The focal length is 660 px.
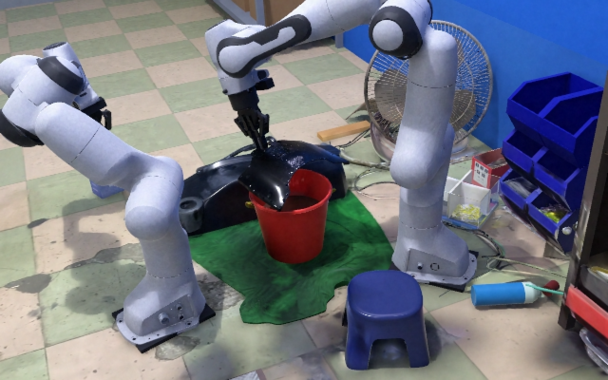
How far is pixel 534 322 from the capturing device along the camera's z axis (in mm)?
1583

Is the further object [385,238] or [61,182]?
[61,182]

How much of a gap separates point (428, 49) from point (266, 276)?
73.1 centimetres

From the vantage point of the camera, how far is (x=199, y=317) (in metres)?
1.640

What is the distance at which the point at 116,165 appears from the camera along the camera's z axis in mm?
1417

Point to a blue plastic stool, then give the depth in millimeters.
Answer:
[382, 295], 1482 millimeters

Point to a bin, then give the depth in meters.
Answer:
(527,115), 1.754 meters

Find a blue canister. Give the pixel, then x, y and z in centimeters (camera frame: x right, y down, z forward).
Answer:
[478,292], at (42.4, 24.8, 161.3)

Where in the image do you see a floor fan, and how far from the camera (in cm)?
[461,116], 215.2 cm

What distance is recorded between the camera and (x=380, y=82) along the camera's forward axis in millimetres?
2169

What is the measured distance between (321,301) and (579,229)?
634mm

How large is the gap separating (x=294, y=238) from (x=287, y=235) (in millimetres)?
22

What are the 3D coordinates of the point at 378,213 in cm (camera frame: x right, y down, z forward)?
(22.6, 7.1, 201.3)

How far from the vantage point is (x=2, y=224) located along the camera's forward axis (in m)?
2.070

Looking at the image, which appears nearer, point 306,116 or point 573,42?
point 573,42

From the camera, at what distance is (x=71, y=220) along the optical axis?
2068mm

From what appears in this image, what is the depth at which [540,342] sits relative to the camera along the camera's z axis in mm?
1527

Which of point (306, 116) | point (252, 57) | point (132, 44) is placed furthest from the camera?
point (132, 44)

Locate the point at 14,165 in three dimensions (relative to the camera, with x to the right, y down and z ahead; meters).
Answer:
(-1.046, -0.088, 2.399)

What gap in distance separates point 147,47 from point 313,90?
108.6 centimetres

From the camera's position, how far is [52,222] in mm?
2065
